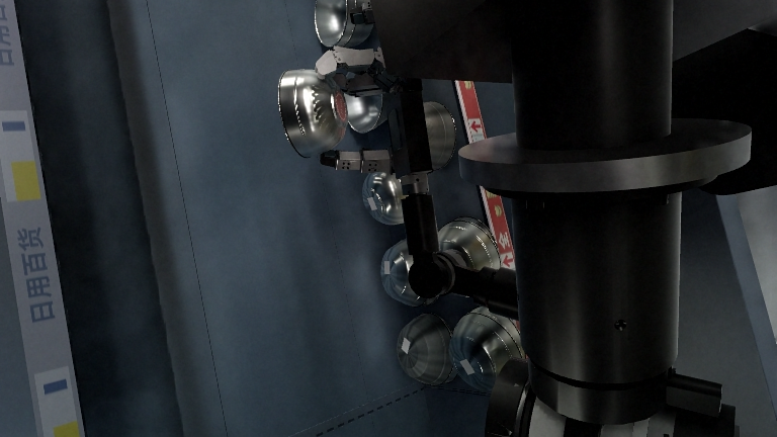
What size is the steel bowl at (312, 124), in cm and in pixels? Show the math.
Physical span: about 12.9 cm
Edge pixels: (306, 70), (320, 153)
Span in the image = sqrt((320 - 306)^2 + (153 - 70)^2) = 84 px
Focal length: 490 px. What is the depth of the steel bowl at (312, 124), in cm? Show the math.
Depth = focal length * physical span / span in the image = 490 * 12.9 / 84 = 75.2 cm
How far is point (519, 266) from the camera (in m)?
0.327
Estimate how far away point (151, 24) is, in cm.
94.6
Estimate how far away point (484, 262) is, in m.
0.883
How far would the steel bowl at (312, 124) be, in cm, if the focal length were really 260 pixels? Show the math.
Depth = focal length * physical span / span in the image = 260 * 12.9 / 84 = 39.9 cm
